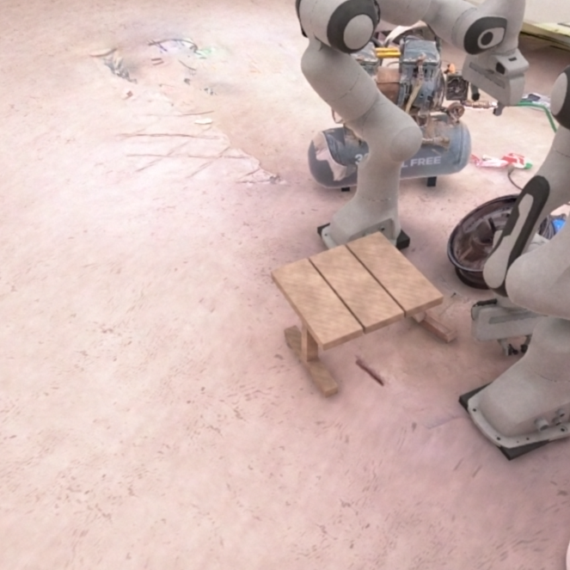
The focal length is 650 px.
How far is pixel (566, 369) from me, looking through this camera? 4.1 ft
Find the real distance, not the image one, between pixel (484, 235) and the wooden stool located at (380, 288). 1.6 ft
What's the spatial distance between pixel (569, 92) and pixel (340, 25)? 1.5 ft
